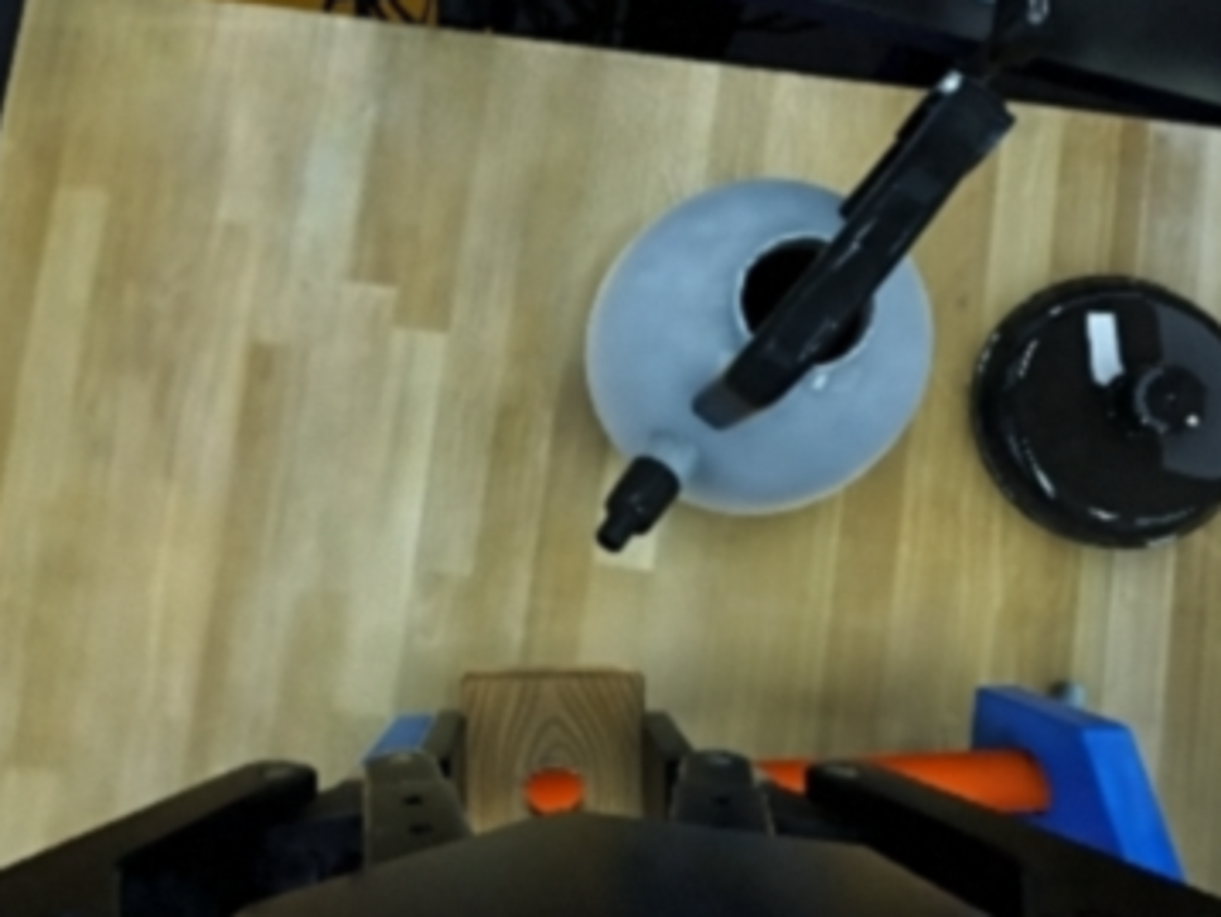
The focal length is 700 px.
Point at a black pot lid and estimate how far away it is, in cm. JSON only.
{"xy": [1093, 403], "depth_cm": 30.2}
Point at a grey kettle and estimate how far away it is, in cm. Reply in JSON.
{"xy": [758, 376], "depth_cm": 19.1}
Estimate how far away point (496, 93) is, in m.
0.34
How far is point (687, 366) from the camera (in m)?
0.25
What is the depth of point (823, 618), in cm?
31.5
